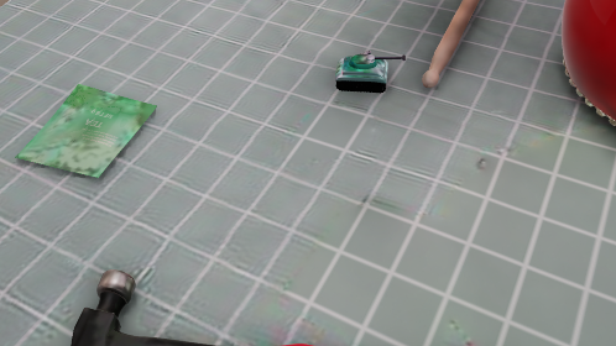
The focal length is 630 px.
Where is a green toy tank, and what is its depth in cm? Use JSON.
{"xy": [363, 72], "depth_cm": 55.4}
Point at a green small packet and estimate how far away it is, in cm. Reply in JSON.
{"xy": [100, 135], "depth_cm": 54.3}
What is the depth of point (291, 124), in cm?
54.6
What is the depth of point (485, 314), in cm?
39.9
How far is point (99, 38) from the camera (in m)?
0.666
